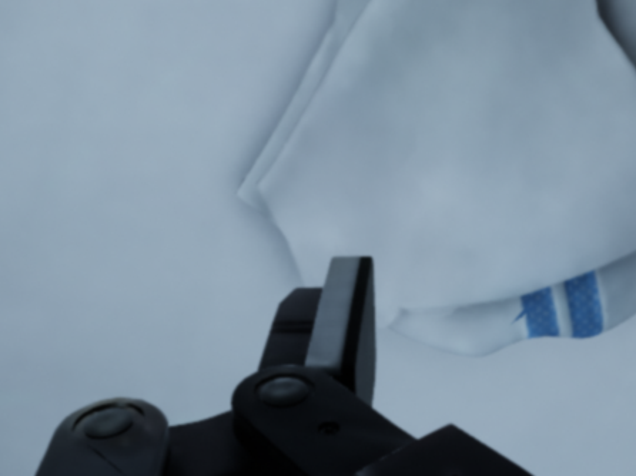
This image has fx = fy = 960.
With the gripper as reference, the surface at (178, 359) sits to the left.
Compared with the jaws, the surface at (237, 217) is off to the left.
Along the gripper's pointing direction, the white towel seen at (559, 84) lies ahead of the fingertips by 9.7 centimeters.
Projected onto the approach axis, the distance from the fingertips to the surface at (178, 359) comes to 16.2 centimeters.
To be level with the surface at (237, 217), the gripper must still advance 16.2 centimeters.
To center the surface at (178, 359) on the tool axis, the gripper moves 12.3 centimeters to the left and 11.0 centimeters down.
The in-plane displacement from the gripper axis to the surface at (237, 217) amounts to 9.8 centimeters to the left and 5.3 centimeters down.
